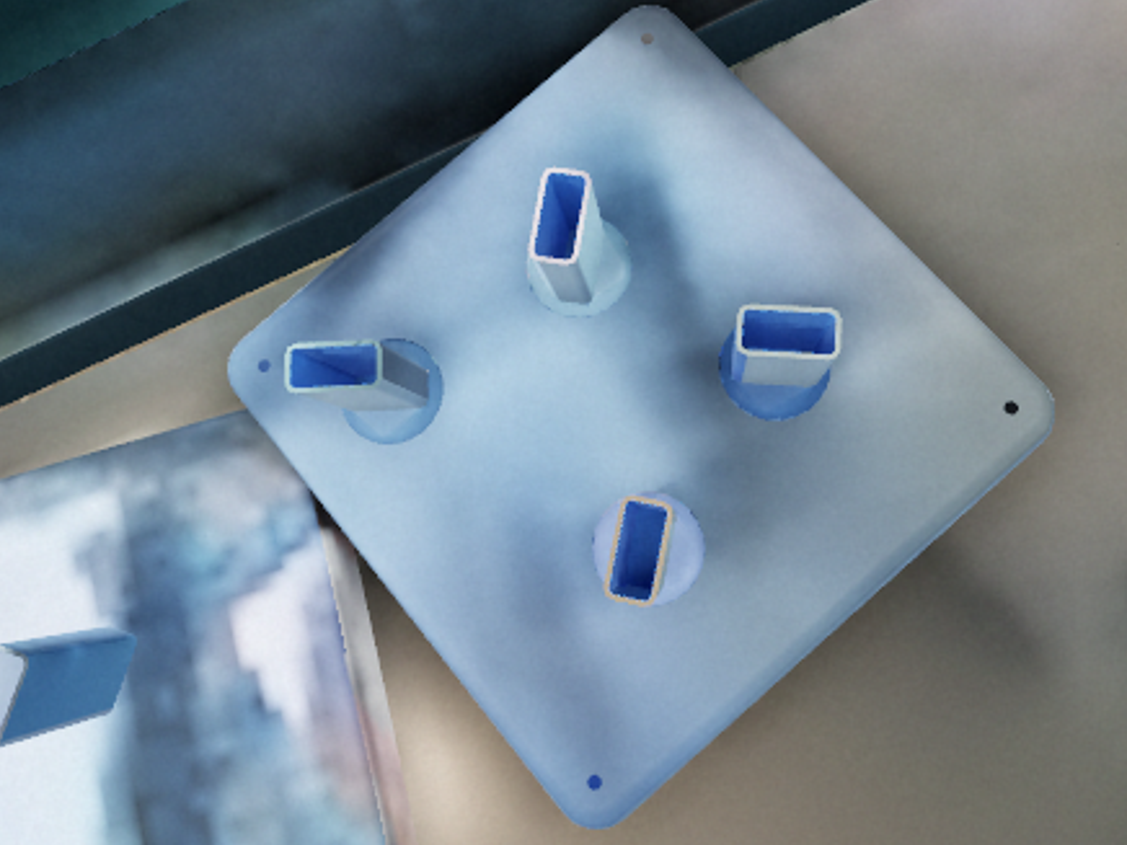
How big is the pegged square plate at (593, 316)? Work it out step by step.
Actual size ≈ 13.3 cm
Edge pixels: (403, 607), (858, 197)
Apparent size = √((858 - 403)² + (607 - 197)²) = 612 px
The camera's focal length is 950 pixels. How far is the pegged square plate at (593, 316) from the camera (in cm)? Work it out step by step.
Distance from the camera = focal length × actual size / apparent size = 950 × 13.3 / 612 = 20.6 cm
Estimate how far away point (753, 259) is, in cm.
20.9
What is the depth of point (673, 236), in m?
0.212
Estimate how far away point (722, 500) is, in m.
0.201
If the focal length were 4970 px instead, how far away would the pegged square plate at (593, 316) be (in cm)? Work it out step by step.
Distance from the camera = focal length × actual size / apparent size = 4970 × 13.3 / 612 = 108.0 cm
